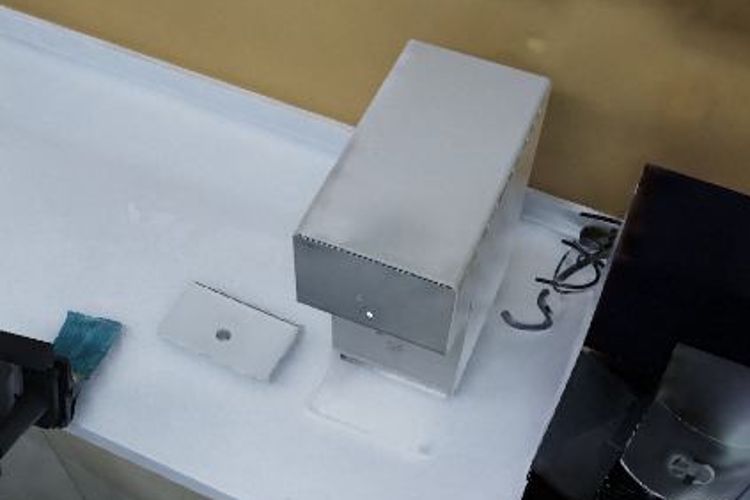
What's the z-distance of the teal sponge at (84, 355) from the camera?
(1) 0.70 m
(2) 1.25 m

2

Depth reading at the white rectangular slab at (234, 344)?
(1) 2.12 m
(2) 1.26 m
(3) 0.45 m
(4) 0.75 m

2

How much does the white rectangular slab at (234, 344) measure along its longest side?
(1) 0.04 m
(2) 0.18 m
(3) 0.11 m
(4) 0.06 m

2

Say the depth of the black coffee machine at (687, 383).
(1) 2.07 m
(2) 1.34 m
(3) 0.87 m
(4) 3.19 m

3

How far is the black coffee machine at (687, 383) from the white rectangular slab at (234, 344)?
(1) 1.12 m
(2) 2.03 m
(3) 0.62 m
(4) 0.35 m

3

